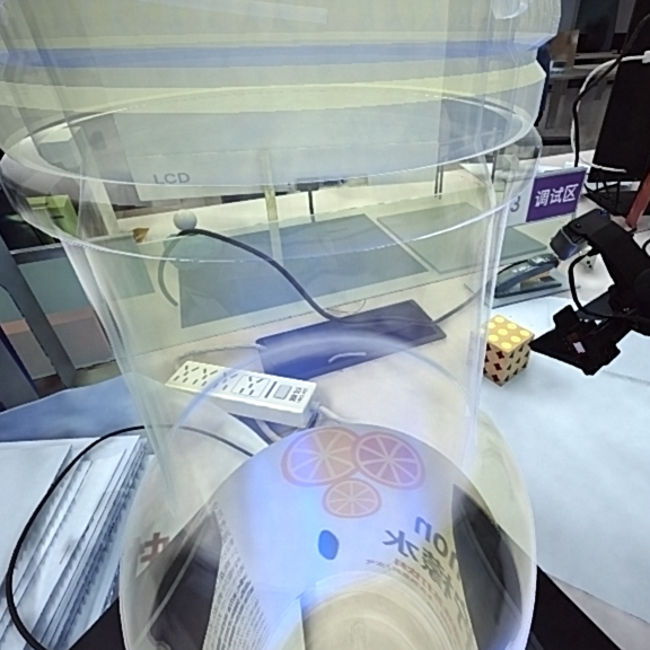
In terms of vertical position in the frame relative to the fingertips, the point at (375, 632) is further down.
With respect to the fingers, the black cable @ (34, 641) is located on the left.
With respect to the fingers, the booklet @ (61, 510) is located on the left.
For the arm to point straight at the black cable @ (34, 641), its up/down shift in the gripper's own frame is 195 millimeters down.
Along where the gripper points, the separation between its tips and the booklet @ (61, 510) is 172 millimeters.
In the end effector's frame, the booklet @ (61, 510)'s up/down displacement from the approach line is 182 millimeters down.
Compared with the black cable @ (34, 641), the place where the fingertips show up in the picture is higher.
